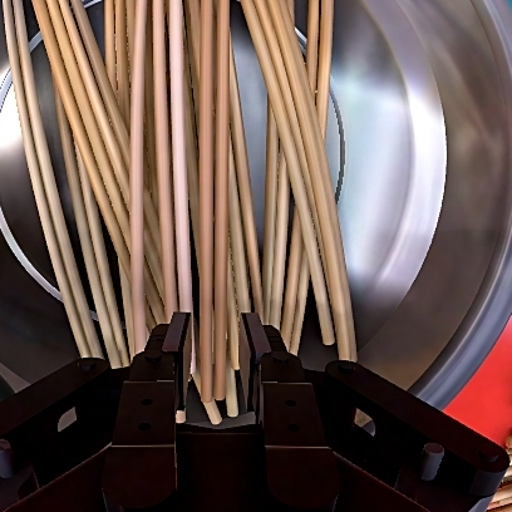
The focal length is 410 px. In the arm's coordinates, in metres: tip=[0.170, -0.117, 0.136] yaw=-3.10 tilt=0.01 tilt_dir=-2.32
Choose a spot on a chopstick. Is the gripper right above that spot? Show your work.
Chopstick: pixel (89, 196)
Going straight down, the gripper lands at: (213, 287)
Offset right in the picture ≈ -0.063 m
Offset up in the picture ≈ 0.052 m
Picture right, in the arm's axes = (cos(yaw), sin(yaw)) = (cos(-3.10), sin(-3.10)) = (-0.999, -0.042)
Picture up, in the arm's axes = (-sin(yaw), cos(yaw)) = (0.042, -0.999)
Move = offset right × picture right + offset up × picture up = -0.063 × (-0.999, -0.042) + 0.052 × (0.042, -0.999) = (0.065, -0.049) m
Goal = tip + move = (0.170, -0.117) + (0.065, -0.049) = (0.235, -0.166) m
Distance to move = √(0.065² + (-0.049)²) = 0.081 m
Lined up (within 0.02 m)? 0.081 ≥ 0.02, so no
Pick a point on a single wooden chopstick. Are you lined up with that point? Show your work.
Single wooden chopstick: pixel (222, 234)
Going straight down, the gripper lands at: (213, 287)
Offset right in the picture ≈ 0.004 m
Offset up in the picture ≈ 0.033 m
Picture right, in the arm's axes = (cos(yaw), sin(yaw)) = (cos(-3.10), sin(-3.10)) = (-0.999, -0.042)
Picture up, in the arm's axes = (-sin(yaw), cos(yaw)) = (0.042, -0.999)
Move = offset right × picture right + offset up × picture up = 0.004 × (-0.999, -0.042) + 0.033 × (0.042, -0.999) = (-0.003, -0.033) m
Goal = tip + move = (0.170, -0.117) + (-0.003, -0.033) = (0.167, -0.150) m
Distance to move = √((-0.003)² + (-0.033)²) = 0.033 m
Lined up (within 0.02 m)? 0.033 ≥ 0.02, so no
